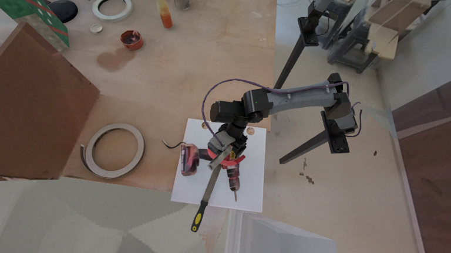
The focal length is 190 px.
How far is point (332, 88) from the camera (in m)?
0.504
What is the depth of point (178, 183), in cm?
75.9
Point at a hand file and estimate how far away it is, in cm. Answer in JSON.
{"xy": [197, 221], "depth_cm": 71.0}
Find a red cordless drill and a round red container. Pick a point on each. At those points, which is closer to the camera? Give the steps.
Red cordless drill: at (191, 168), depth ≈ 69.7 cm
Round red container: at (130, 40), depth ≈ 101.2 cm
Compare the depths: 69.7 < 101.2
Closer: red cordless drill
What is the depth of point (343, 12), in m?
1.728
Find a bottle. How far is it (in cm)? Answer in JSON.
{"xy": [167, 21], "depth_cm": 102.0}
